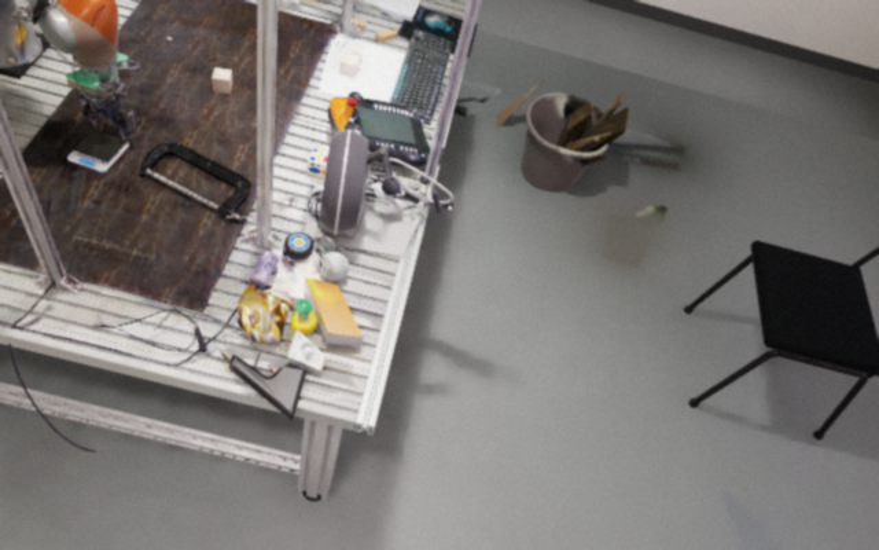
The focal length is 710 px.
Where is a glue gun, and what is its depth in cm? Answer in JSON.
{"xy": [284, 389], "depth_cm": 156.9}
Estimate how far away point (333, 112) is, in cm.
201.4
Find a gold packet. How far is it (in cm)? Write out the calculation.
Position in the image: (263, 322)
Edges: (237, 305), (284, 323)
Size in the image = sqrt((284 - 237)**2 + (323 - 305)**2) = 50 px
Actual size ~ 11.6 cm
Depth = focal length * actual size / size in the image = 710 * 11.6 / 50 = 164.7 cm
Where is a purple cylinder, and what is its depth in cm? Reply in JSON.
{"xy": [264, 270], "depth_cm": 173.4}
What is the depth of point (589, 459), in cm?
247.3
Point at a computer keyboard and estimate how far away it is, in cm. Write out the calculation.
Position in the image: (423, 51)
Edges: (401, 69), (441, 83)
Size in the image = sqrt((441 - 401)**2 + (83 - 69)**2) = 42 px
Actual size ~ 14.0 cm
Depth = focal length * actual size / size in the image = 710 * 14.0 / 42 = 236.7 cm
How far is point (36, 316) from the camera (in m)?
1.588
